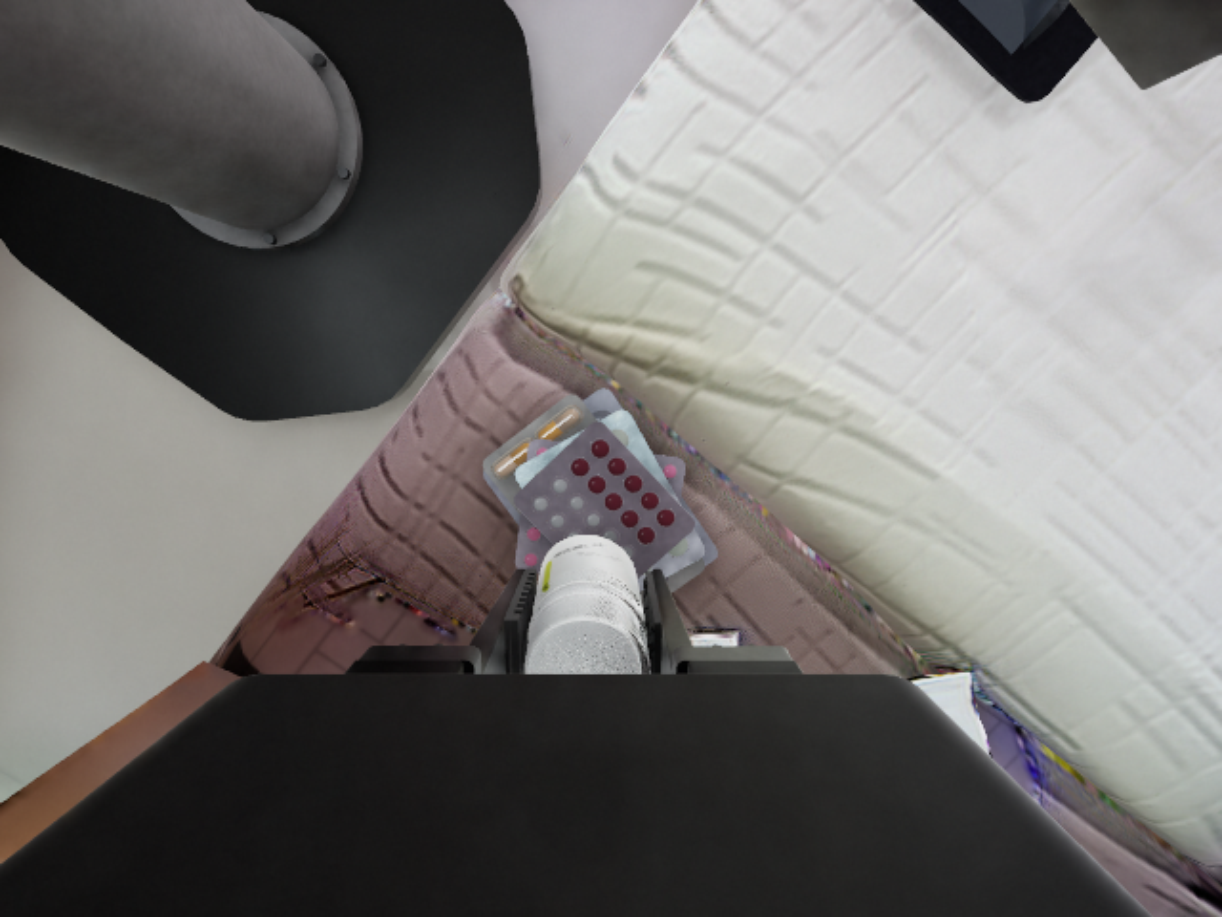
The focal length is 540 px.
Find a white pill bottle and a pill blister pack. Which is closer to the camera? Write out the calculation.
White pill bottle: at (592, 556), depth ≈ 18.7 cm
Pill blister pack: at (560, 495), depth ≈ 23.0 cm
Depths: 18.7 < 23.0
Closer: white pill bottle
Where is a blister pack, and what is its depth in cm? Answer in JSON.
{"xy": [642, 453], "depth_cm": 23.3}
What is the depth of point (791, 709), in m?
0.095
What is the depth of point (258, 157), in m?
0.435
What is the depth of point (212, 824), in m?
0.071
